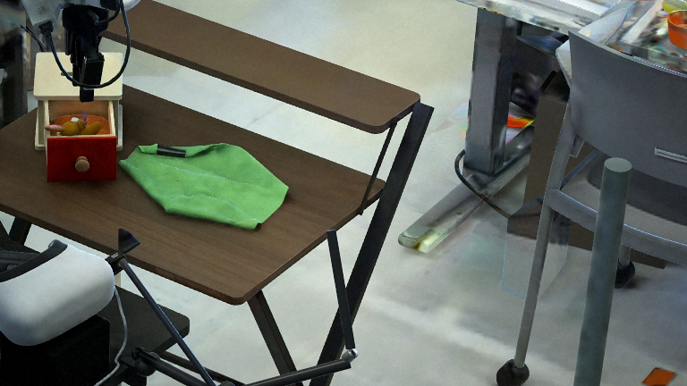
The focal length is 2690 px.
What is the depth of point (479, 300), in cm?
553.0
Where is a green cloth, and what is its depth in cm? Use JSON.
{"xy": [245, 189], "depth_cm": 449.3}
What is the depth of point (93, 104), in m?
4.557
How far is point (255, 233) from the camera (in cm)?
438.4
